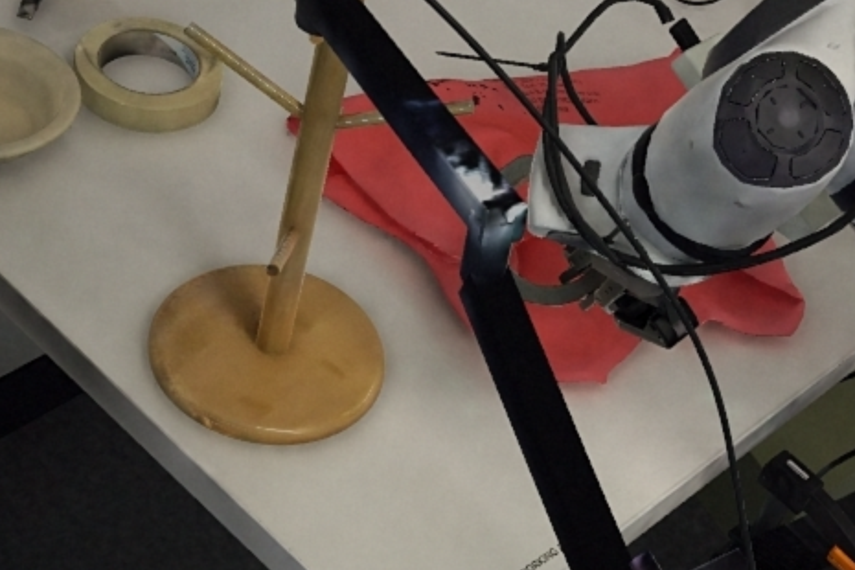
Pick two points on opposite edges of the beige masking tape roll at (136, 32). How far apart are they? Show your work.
True span ≈ 11.5 cm
Edge pixels: (73, 64), (222, 85)
Apparent span = √((222 − 73)² + (85 − 64)²) = 150 px
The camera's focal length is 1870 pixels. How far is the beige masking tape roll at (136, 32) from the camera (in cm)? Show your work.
Depth = focal length × true span / apparent span = 1870 × 11.5 / 150 = 143.4 cm
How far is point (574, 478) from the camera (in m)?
0.77
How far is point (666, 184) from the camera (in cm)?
97.1
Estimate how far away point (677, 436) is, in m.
1.34
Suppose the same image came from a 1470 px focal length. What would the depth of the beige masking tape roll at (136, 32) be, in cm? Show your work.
Depth = focal length × true span / apparent span = 1470 × 11.5 / 150 = 112.7 cm
